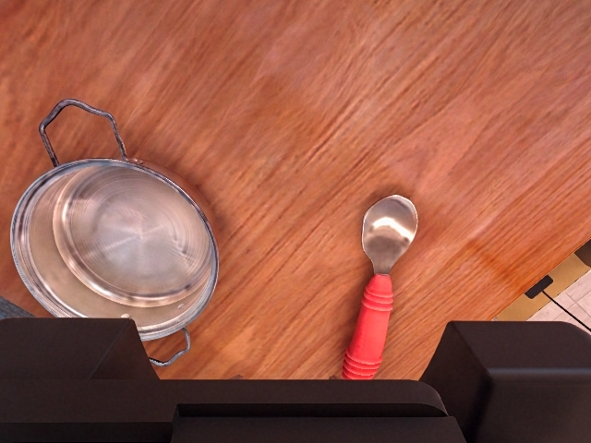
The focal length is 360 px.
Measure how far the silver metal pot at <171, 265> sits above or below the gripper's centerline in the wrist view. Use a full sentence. In the eye-in-hand camera, the up/down gap between the gripper's aim and the silver metal pot is 1.4 cm up.
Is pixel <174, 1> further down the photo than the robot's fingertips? No.
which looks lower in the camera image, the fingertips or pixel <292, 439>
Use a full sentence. In the camera image, pixel <292, 439> appears lower than the fingertips.
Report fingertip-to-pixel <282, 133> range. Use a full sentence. Distance from the claw tips to pixel <282, 133> is estimated at 12.1 cm.
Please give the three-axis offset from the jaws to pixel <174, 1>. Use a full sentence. Reaching pixel <174, 1> means the fingers travel 5.1 cm left, 14.9 cm up and 8.6 cm forward.
